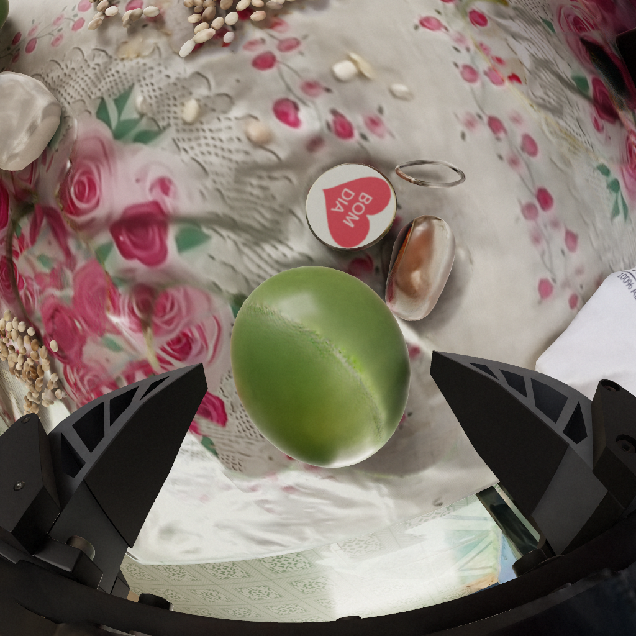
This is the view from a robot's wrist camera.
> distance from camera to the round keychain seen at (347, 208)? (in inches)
Roughly 4.8 inches
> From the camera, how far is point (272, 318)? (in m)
Roughly 0.102 meters
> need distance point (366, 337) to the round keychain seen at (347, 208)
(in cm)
Roughly 5.6 centimeters
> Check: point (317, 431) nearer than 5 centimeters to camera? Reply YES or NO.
NO
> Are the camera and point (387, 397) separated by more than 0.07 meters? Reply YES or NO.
YES
